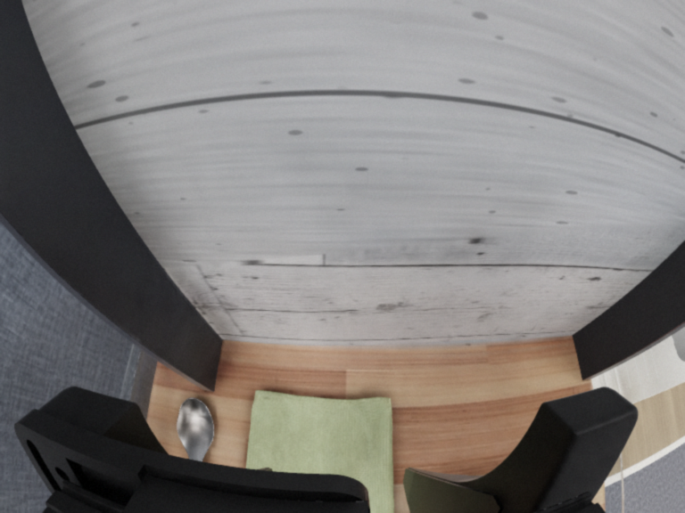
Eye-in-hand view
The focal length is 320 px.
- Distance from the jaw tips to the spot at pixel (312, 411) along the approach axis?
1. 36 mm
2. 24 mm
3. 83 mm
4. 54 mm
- 3
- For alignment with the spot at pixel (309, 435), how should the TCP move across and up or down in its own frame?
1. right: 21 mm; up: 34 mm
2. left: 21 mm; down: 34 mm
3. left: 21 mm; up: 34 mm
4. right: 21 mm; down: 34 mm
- 2
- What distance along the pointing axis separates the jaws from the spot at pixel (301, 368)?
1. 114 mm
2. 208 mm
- 1
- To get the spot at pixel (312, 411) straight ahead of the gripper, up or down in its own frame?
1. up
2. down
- 2
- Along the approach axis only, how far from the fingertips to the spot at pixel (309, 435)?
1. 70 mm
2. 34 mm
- 1
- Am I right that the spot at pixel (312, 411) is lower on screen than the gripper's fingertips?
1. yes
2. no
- 2
